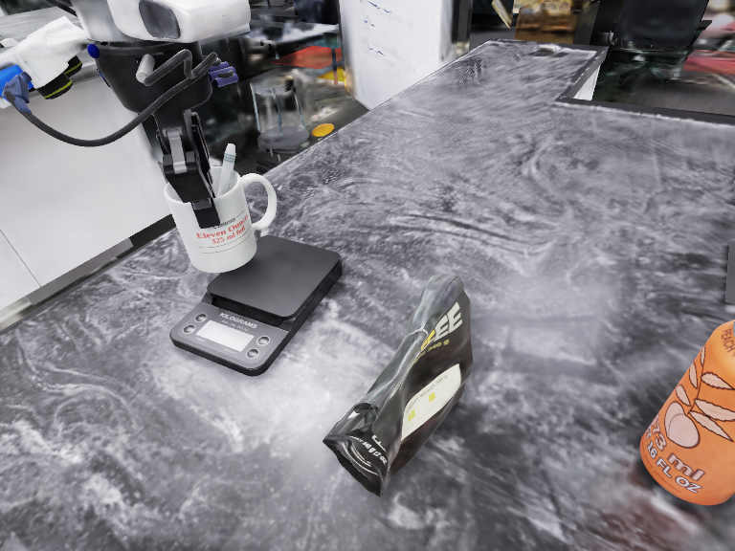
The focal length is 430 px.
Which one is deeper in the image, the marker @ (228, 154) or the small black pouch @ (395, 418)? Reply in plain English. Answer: Of the small black pouch @ (395, 418) and the marker @ (228, 154), the one sitting further away is the marker.
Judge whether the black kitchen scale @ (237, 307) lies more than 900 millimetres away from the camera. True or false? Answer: False
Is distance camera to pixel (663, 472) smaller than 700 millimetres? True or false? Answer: True
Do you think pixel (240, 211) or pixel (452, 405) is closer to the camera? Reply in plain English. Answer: Of pixel (240, 211) and pixel (452, 405), the shallower in depth is pixel (452, 405).
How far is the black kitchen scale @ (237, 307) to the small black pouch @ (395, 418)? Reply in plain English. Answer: The direct distance between the black kitchen scale @ (237, 307) and the small black pouch @ (395, 418) works out to 280 millimetres.
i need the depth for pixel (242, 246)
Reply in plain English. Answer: Measured from the camera, pixel (242, 246) is 501 millimetres away.
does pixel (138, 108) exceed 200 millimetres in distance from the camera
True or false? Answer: True
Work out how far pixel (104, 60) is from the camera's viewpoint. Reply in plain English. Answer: The distance between the lens and pixel (104, 60) is 331 millimetres.
